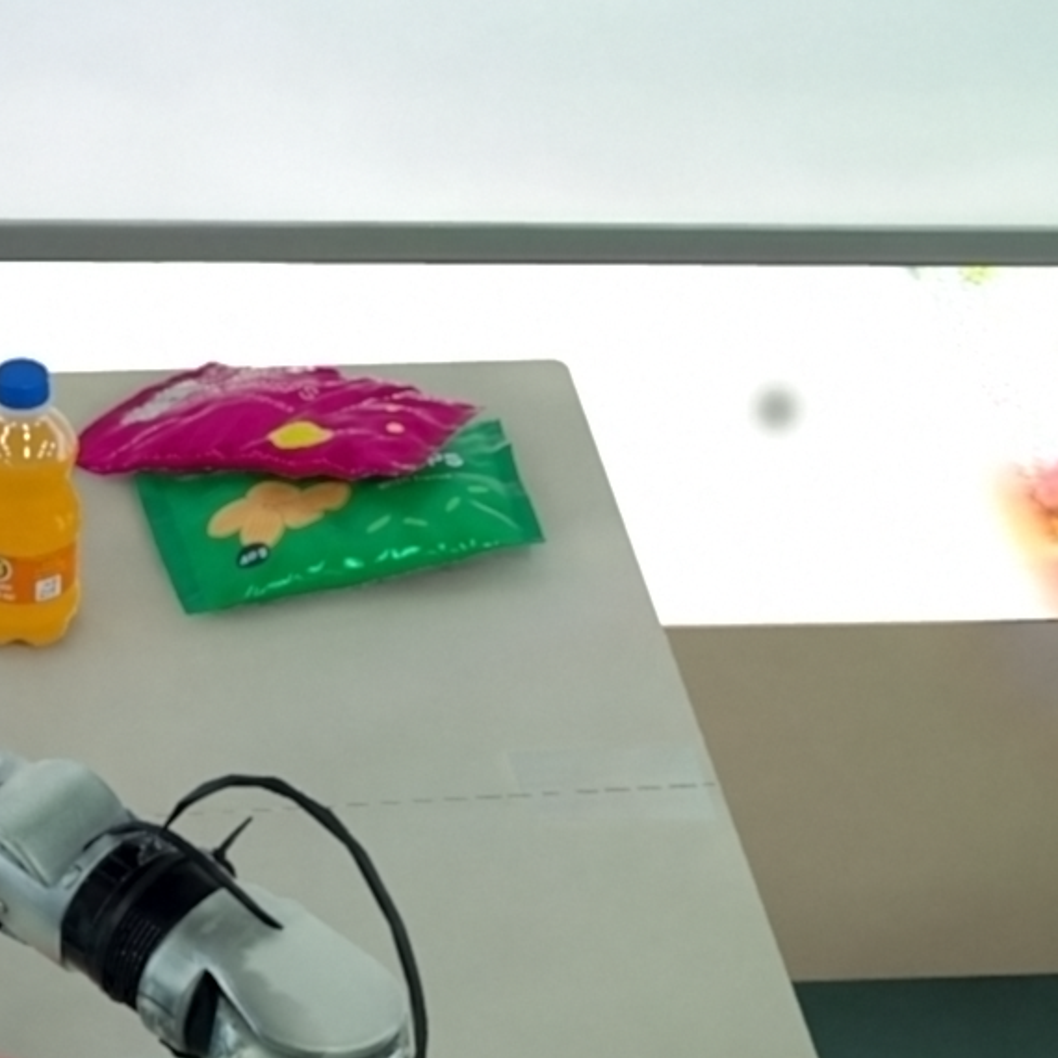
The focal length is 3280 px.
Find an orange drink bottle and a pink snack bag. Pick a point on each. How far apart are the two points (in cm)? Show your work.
Orange drink bottle: at (36, 539), depth ≈ 166.6 cm
Pink snack bag: at (349, 427), depth ≈ 181.2 cm
Gap across the image ≈ 16.6 cm
Depth gap = 181.2 - 166.6 = 14.6 cm
Total distance = √(gap across the image² + depth gap²) = √(16.6² + 14.6²) = 22.1 cm
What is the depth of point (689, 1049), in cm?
152.1
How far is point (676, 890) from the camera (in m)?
1.607
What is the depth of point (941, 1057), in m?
2.613
